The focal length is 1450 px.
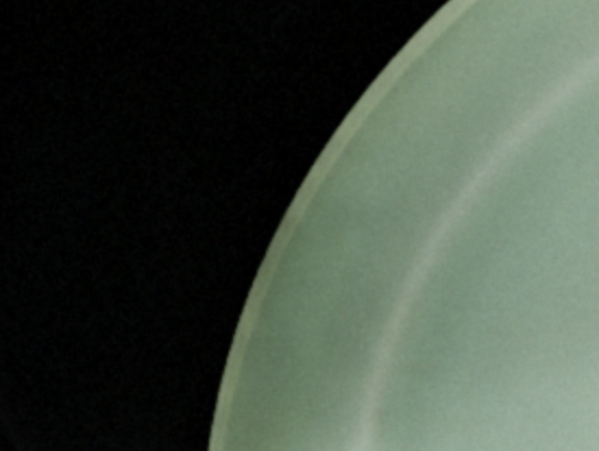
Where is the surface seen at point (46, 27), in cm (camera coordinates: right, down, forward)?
(-3.4, -2.7, 19.6)

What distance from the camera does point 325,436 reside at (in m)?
0.18

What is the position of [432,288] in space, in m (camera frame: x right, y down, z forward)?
(0.016, 0.008, 0.177)

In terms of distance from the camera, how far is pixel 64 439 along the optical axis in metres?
0.21

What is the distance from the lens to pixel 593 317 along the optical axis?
16.9 centimetres

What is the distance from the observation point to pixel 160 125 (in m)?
0.19

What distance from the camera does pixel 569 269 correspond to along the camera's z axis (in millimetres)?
169

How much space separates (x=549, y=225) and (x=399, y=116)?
24 mm

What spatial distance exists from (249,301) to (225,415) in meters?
0.01

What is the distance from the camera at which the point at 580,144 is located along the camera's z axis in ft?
0.55

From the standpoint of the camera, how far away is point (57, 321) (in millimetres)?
204

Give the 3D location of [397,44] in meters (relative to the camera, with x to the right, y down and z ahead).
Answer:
(0.012, -0.022, 0.177)

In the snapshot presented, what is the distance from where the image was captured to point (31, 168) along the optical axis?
20.1 centimetres

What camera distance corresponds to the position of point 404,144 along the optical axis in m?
0.16
